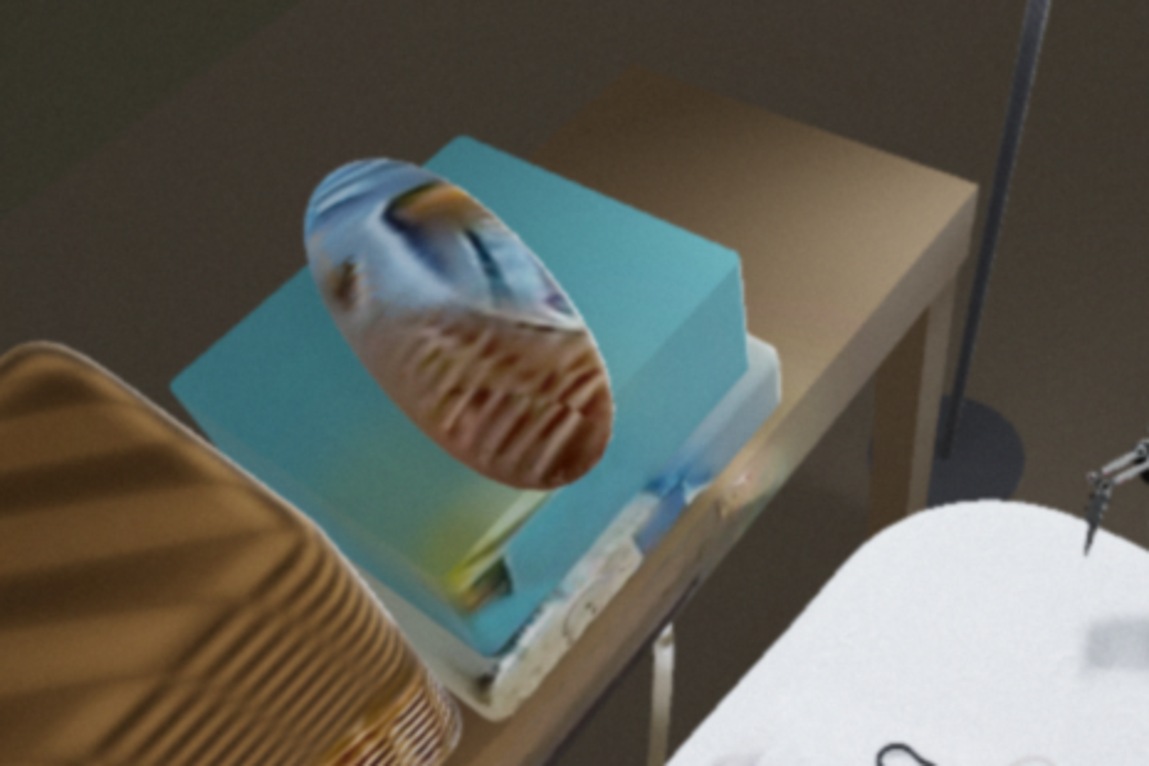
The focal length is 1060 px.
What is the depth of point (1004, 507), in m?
1.176
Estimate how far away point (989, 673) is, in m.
1.046
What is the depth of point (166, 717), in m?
0.544
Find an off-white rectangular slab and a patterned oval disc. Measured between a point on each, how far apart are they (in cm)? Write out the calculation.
Off-white rectangular slab: at (586, 581), depth ~ 81.4 cm
Patterned oval disc: at (448, 310), depth ~ 74.5 cm
Offset across the image ~ 21.8 cm
Depth offset = 81.4 - 74.5 = 6.9 cm
Straight-line distance = sqrt(offset across the image**2 + depth offset**2) = sqrt(21.8**2 + 6.9**2) = 22.9 cm
